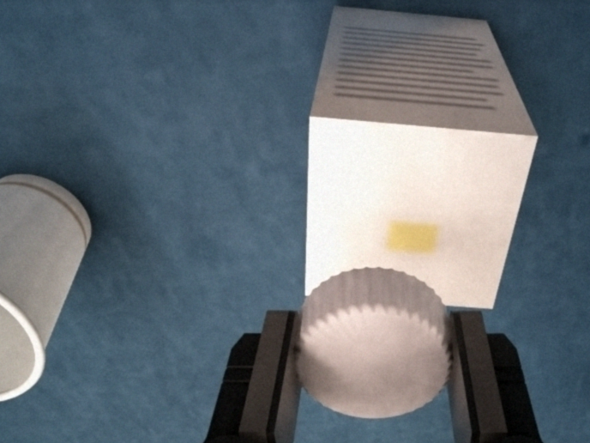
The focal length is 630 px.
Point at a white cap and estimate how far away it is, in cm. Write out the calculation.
Pixel: (370, 348)
Edge pixels: (294, 342), (451, 342)
Size in the image = 451 − 294 = 157 px
Physical size ≈ 3.4 cm
Depth = focal length × physical size / size in the image = 630 × 3.4 / 157 = 13.6 cm
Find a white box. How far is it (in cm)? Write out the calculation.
Pixel: (400, 130)
Edge pixels: (308, 149), (529, 166)
Size in the image = √((529 − 308)² + (166 − 149)²) = 222 px
Physical size ≈ 6.2 cm
Depth = focal length × physical size / size in the image = 630 × 6.2 / 222 = 17.6 cm
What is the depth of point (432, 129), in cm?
17.0
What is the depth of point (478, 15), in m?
0.257
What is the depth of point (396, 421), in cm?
41.3
